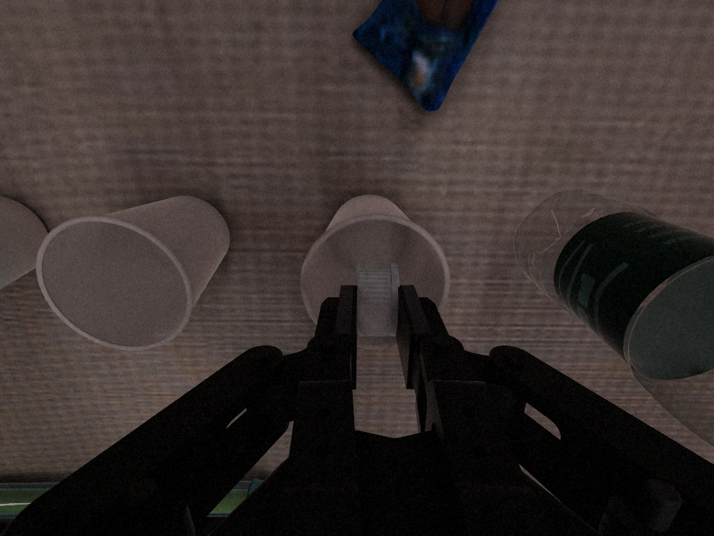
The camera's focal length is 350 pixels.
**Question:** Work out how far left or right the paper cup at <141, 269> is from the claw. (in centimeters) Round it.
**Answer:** 14 cm to the left

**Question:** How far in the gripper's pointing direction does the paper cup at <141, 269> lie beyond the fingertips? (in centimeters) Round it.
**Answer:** 8 cm

